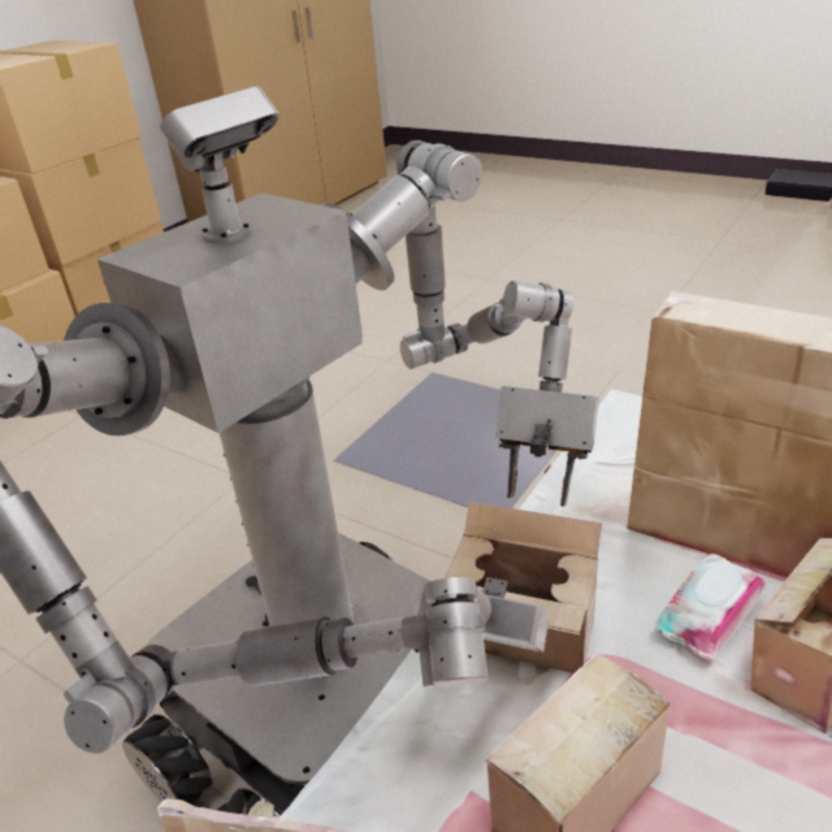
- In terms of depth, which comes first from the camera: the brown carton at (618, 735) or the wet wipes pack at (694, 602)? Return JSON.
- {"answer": "brown carton"}
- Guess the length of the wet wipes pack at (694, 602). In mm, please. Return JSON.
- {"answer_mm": 153}
